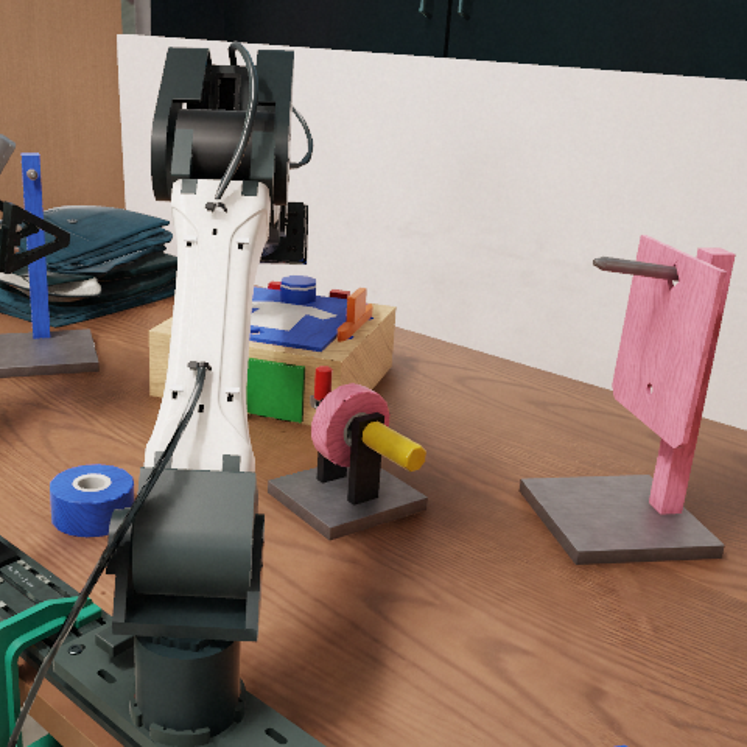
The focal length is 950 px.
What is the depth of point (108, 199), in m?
1.73
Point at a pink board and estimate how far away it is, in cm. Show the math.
Pixel: (652, 352)
Opposite edges: (644, 424), (684, 252)
Size in pixels = √((684 − 644)² + (424 − 252)²) = 177 px
Physical size ≈ 15.1 cm
Depth = focal length × physical size ÷ size in pixels = 950 × 15.1 ÷ 177 = 81.0 cm
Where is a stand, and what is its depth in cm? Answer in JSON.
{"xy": [80, 347], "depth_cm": 121.0}
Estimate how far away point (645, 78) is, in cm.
104.2
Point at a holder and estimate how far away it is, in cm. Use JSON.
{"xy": [340, 505], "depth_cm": 84.2}
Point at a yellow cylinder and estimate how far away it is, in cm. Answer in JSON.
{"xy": [410, 453], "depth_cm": 77.1}
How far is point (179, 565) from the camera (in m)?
0.52
